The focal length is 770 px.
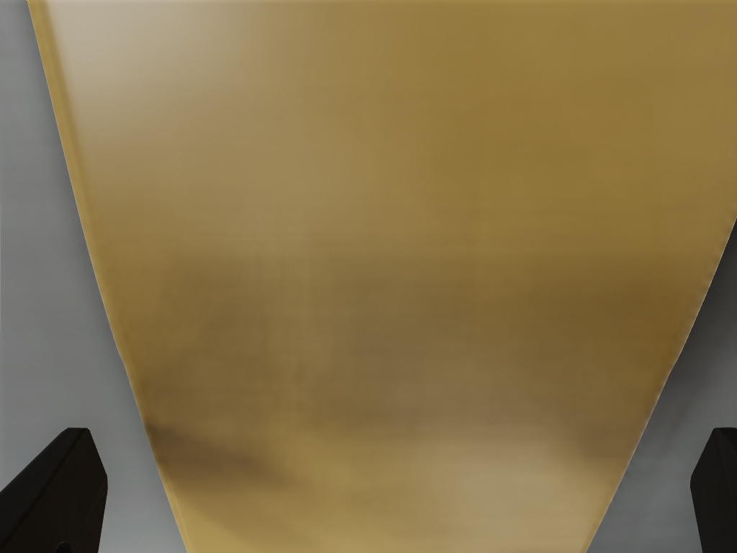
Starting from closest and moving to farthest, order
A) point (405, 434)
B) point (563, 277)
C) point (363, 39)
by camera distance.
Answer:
point (363, 39) < point (563, 277) < point (405, 434)

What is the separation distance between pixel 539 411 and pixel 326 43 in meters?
0.06

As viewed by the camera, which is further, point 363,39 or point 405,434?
point 405,434

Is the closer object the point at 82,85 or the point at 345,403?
the point at 82,85

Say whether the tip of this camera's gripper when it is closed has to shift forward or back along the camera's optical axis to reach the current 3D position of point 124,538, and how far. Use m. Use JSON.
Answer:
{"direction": "forward", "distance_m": 0.057}

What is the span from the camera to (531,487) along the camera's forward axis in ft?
0.42

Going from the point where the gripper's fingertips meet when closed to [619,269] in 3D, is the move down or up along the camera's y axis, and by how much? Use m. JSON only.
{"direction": "up", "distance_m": 0.026}

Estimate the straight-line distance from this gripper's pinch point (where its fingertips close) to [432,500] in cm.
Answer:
2.1

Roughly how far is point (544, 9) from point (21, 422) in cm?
12.0

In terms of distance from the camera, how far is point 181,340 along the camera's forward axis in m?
0.10

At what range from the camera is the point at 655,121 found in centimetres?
8.2

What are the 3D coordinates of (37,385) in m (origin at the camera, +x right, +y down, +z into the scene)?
(-0.059, 0.019, 0.137)

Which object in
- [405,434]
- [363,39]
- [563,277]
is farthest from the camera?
[405,434]

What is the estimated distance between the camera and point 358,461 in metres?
0.12

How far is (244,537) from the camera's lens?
0.451ft

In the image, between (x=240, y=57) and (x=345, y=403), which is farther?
(x=345, y=403)

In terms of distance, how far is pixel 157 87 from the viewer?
0.258ft

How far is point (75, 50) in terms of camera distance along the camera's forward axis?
0.08 metres

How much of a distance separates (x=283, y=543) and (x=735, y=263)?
0.09 meters

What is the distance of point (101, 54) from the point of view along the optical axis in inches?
3.01

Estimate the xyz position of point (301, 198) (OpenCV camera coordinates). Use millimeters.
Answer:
(-8, -9, 88)

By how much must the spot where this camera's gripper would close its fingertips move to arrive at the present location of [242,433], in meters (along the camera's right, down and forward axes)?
(-0.024, -0.002, 0.004)

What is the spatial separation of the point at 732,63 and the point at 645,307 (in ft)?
0.11

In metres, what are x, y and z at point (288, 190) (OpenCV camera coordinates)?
(-0.009, -0.010, 0.087)

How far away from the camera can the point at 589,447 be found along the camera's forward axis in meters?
0.12

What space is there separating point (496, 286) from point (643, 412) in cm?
3.5
